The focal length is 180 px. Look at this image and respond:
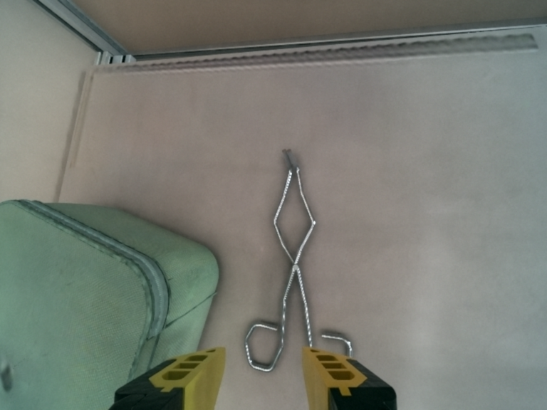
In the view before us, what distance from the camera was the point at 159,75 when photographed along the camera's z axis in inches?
10.39

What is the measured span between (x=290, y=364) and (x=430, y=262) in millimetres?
170

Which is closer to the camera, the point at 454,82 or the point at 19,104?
the point at 454,82

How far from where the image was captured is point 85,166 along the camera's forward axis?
11.41 inches

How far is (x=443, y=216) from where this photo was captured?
6.42 inches

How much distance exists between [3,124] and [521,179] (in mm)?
603

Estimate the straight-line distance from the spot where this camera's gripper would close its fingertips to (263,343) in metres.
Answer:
0.082

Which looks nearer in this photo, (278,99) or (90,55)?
(278,99)

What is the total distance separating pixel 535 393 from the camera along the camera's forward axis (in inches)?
5.49

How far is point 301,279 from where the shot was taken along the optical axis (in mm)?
187

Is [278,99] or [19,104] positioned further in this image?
[19,104]

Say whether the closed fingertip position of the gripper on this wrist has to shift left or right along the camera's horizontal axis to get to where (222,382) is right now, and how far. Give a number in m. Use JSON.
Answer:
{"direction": "left", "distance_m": 0.051}

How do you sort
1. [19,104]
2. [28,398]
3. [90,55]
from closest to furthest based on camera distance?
1. [28,398]
2. [19,104]
3. [90,55]

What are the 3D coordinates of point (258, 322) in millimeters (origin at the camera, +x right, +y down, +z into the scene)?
(-17, 128, 196)

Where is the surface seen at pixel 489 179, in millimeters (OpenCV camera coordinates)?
(189, -23, 157)

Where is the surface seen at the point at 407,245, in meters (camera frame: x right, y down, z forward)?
(0.125, 0.038, 0.169)

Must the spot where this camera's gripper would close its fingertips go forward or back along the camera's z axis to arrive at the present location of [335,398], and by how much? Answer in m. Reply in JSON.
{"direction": "back", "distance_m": 0.059}

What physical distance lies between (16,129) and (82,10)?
0.689ft

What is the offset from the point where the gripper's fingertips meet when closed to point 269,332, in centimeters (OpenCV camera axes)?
(0.3, 3.1, 6.8)

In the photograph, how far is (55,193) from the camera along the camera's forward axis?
0.312 meters

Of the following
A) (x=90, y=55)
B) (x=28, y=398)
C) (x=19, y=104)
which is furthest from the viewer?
(x=90, y=55)

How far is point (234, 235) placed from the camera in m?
0.214

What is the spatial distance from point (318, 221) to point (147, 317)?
162 millimetres

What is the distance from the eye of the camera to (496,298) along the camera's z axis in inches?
5.89

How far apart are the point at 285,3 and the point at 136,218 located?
13.14 inches

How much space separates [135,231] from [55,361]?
0.106 meters

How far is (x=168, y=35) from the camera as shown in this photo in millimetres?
299
